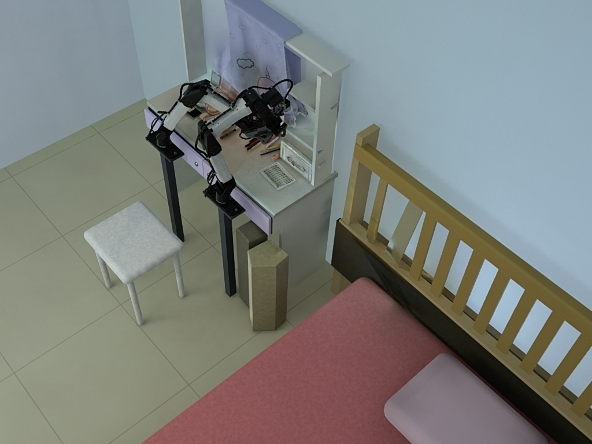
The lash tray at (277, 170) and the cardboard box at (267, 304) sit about 0.65 m from each other.
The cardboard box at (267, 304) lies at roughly 3.29 m from the camera.
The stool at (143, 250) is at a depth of 3.22 m.
